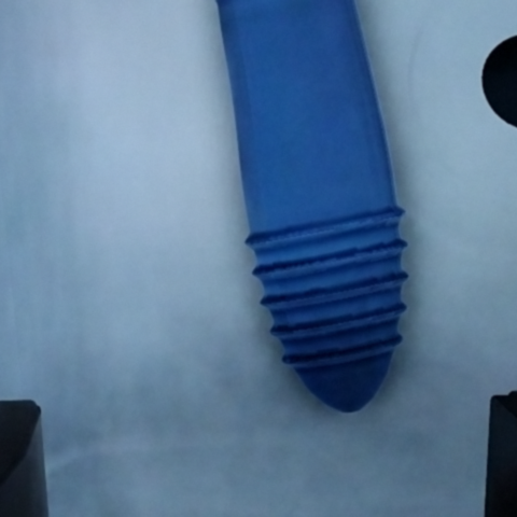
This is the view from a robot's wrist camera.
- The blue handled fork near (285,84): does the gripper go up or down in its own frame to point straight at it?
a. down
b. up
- b
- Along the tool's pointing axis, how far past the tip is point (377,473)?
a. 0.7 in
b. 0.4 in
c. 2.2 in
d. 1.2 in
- c
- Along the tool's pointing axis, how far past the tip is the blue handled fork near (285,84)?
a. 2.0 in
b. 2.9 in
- a
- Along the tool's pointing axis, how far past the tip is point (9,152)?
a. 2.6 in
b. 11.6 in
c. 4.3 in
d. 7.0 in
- a
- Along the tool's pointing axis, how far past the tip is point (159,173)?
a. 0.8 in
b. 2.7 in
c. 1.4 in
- b
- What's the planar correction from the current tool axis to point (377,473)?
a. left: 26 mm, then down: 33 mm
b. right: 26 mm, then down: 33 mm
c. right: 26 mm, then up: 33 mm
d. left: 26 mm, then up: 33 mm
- b
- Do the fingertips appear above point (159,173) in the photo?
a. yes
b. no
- b
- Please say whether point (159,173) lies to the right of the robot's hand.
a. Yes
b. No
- b
